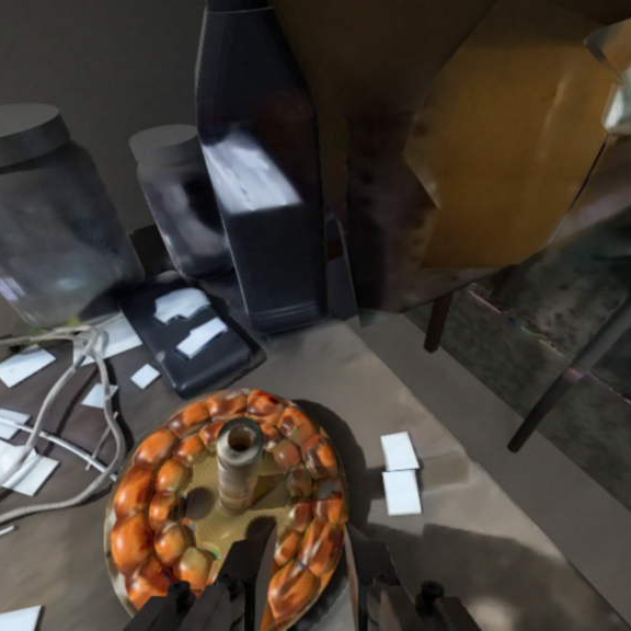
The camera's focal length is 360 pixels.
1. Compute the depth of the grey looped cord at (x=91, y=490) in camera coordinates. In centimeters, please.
approximately 22.6 centimeters
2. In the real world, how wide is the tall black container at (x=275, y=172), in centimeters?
approximately 7.3 centimeters
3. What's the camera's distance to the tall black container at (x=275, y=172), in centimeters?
approximately 22.7 centimeters
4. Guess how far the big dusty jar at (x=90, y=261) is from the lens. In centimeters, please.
approximately 30.6 centimeters
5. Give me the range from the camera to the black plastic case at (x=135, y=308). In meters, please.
approximately 0.335 meters
